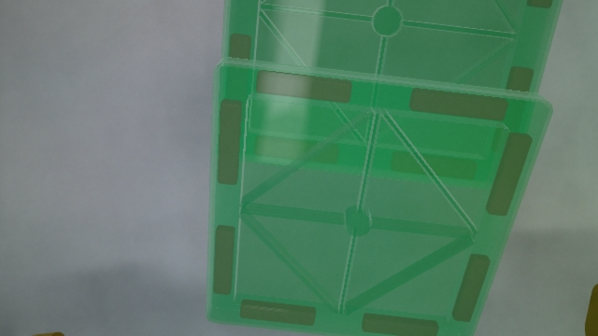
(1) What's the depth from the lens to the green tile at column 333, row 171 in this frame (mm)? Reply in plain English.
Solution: 119 millimeters, roughly.
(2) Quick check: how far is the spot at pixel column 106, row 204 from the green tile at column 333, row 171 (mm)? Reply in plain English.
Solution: I'd say 64 millimeters.
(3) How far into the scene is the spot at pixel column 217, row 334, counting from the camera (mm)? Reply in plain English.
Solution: Maybe 151 millimeters.
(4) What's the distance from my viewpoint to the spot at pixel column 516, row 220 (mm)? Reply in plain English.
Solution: The depth is 136 millimeters.
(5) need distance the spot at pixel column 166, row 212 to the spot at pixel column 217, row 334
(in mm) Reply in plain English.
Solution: Best guess: 42 millimeters.
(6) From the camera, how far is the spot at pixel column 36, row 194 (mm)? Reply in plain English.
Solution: Approximately 138 millimeters.
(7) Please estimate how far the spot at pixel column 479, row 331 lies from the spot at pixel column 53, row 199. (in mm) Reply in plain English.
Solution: roughly 127 millimeters
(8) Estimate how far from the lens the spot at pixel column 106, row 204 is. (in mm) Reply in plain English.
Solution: 138 millimeters, roughly.
